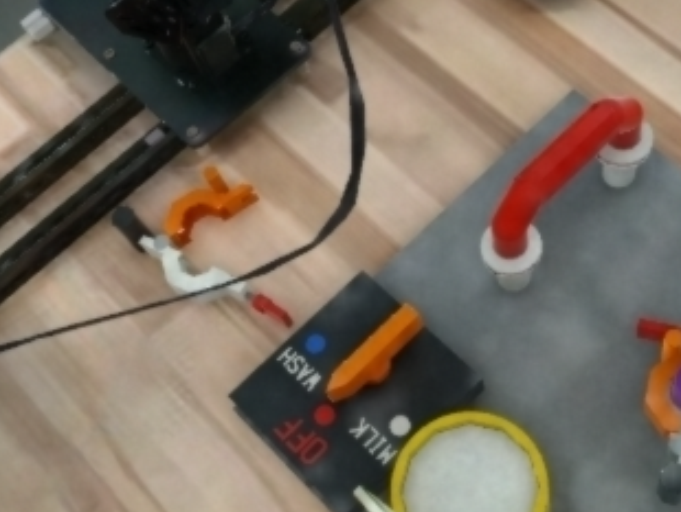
What's the distance between the bent red pipe seen at x=512, y=247 and the point at x=548, y=179?
(A) 2.7 cm (B) 5.1 cm
=> B
Who's farther from the camera here, the point at x=240, y=401 or the point at x=58, y=295?
(A) the point at x=240, y=401 (B) the point at x=58, y=295
=> B
Which of the two, the bent red pipe seen at x=512, y=247 or the point at x=330, y=183, is further from the camera?
(A) the point at x=330, y=183 (B) the bent red pipe seen at x=512, y=247
=> A
